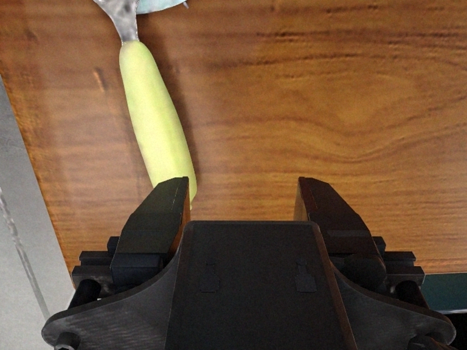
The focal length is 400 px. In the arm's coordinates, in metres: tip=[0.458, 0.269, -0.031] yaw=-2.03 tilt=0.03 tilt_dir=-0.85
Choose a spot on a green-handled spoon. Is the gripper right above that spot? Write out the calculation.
Green-handled spoon: at (174, 157)
Spot straight below the gripper: (239, 137)
Offset right in the picture ≈ -0.031 m
Offset up in the picture ≈ -0.004 m
Picture right, in the arm's axes = (cos(yaw), sin(yaw)) = (cos(-2.03), sin(-2.03)) = (-0.443, -0.896)
Picture up, in the arm's axes = (-sin(yaw), cos(yaw)) = (0.896, -0.443)
Move = offset right × picture right + offset up × picture up = -0.031 × (-0.443, -0.896) + (-0.004) × (0.896, -0.443) = (0.010, 0.030) m
Goal = tip + move = (0.458, 0.269) + (0.010, 0.030) = (0.468, 0.299) m
Length of the move = √(0.010² + 0.030²) = 0.032 m
Lined up (within 0.02 m)? 0.032 ≥ 0.02, so no
